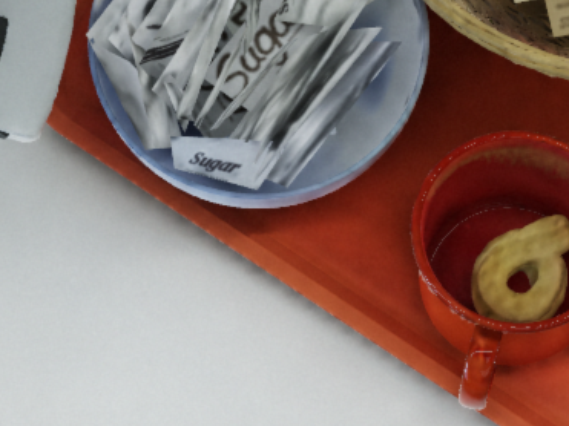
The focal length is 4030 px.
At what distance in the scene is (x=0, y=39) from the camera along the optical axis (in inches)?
61.27

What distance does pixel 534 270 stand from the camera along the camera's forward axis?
5.877 ft

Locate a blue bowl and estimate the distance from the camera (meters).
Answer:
[287, 71], 1.764 meters

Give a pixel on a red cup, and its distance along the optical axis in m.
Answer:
(528, 173), 1.777 m

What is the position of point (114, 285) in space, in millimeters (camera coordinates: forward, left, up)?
(1808, 76, -33)

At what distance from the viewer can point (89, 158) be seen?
5.994 feet

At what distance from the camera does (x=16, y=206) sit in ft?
5.974

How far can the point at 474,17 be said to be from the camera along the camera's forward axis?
5.663ft

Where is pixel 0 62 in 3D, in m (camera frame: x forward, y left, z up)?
(1.558, 0.110, 0.058)

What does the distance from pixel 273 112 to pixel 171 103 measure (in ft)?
0.155

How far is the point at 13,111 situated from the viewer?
156.0 centimetres

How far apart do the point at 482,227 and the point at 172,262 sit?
0.140 metres

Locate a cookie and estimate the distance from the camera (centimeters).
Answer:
(551, 238), 178.7 centimeters

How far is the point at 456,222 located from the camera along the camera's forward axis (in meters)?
1.808

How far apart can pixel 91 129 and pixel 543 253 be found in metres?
0.212

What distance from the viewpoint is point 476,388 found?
172.9 cm
